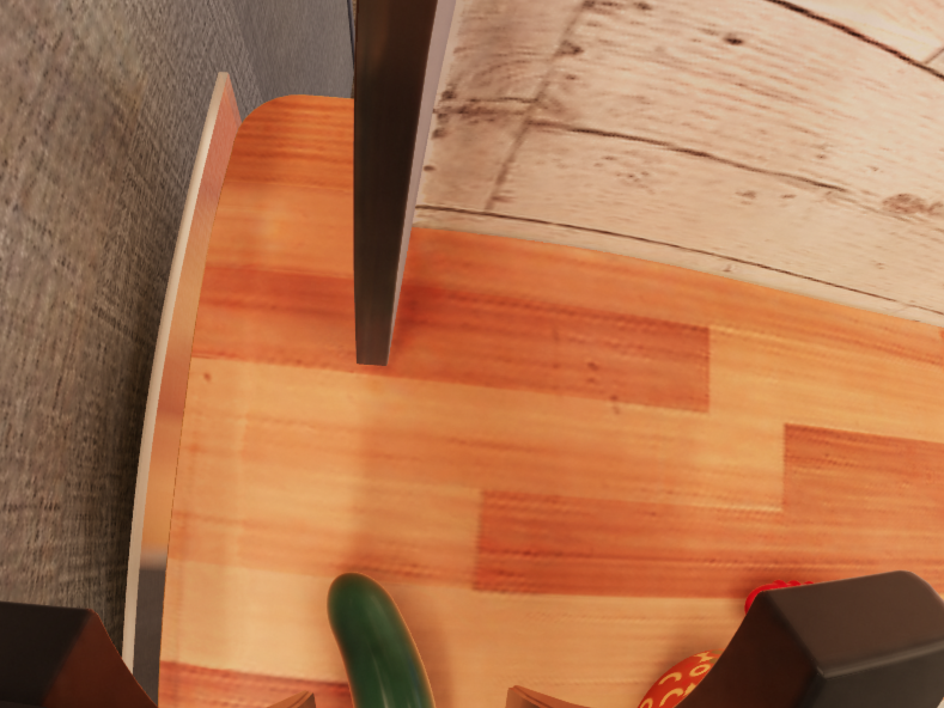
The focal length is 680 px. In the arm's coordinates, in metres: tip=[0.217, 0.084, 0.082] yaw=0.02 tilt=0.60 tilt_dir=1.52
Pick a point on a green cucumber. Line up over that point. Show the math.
Green cucumber: pixel (364, 612)
Where the gripper would land: (407, 691)
Error right in the picture ≈ -0.011 m
Error up in the picture ≈ 0.020 m
Picture right, in the arm's axes = (cos(yaw), sin(yaw)) = (cos(0.02), sin(0.02)) = (1.000, 0.020)
Picture up, in the arm's axes = (-sin(yaw), cos(yaw)) = (-0.020, 1.000)
Move = error right · picture right + error up · picture up = -0.011 · (1.000, 0.020) + 0.020 · (-0.020, 1.000) = (-0.011, 0.020) m
New position = tip + move = (0.217, 0.084) + (-0.011, 0.020) = (0.206, 0.104) m
Distance to move = √((-0.011)² + 0.020²) = 0.023 m
Lined up already (within 0.02 m)? 0.023 ≥ 0.02, so no
